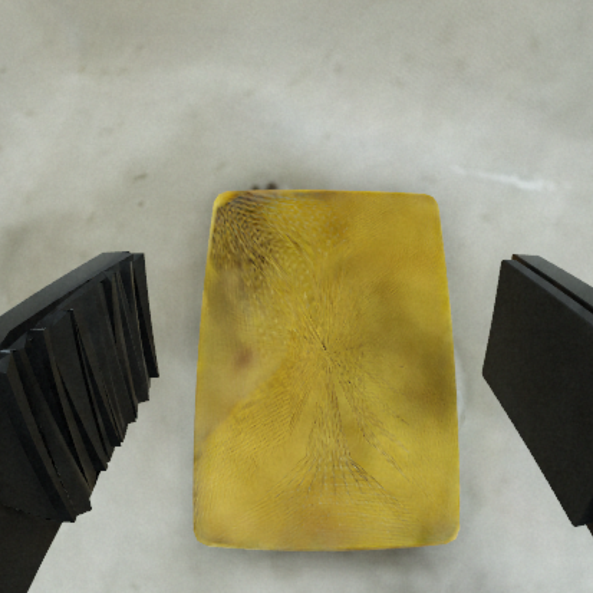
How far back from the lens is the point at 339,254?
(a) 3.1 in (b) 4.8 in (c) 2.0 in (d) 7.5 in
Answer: (b) 4.8 in
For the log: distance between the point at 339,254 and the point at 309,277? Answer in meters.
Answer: 0.011 m
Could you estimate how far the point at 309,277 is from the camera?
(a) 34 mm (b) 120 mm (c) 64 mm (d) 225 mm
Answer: (b) 120 mm
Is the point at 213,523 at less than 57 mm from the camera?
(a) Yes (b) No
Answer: (b) No
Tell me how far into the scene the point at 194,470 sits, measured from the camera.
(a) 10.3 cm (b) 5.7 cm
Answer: (a) 10.3 cm
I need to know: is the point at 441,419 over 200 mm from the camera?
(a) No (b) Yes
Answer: (a) No
